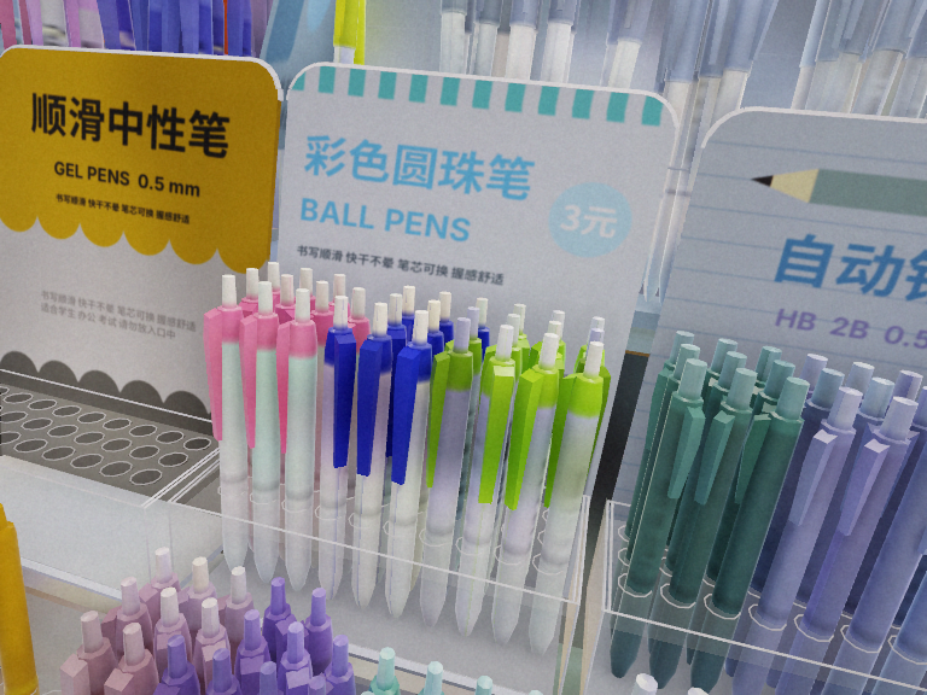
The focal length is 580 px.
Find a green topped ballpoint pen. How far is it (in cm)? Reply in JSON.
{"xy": [531, 422], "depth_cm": 20.9}
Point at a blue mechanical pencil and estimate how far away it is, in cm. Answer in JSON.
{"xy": [870, 634], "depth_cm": 20.5}
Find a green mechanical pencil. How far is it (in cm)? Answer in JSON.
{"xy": [688, 408], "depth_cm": 19.5}
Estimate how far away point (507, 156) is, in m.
0.249
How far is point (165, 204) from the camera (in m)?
0.289
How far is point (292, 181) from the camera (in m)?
0.270
